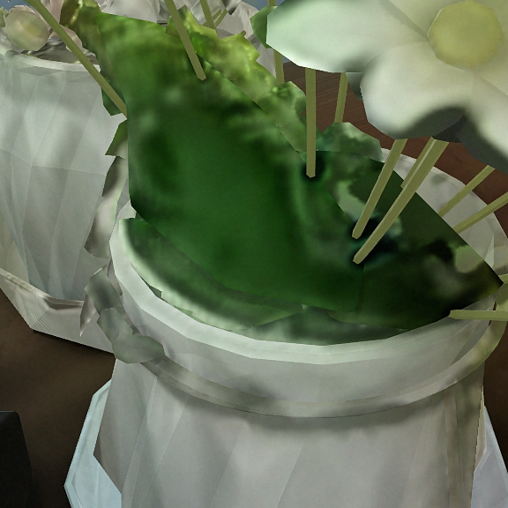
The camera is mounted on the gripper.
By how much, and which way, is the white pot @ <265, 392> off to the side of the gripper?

left by 0.007 metres

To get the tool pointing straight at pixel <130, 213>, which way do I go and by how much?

left by 0.035 metres, then up by 0.020 metres

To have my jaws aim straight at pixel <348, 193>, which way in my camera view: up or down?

up

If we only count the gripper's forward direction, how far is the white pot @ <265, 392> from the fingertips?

0.008 metres

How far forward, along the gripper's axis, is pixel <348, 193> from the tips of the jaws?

0.030 metres

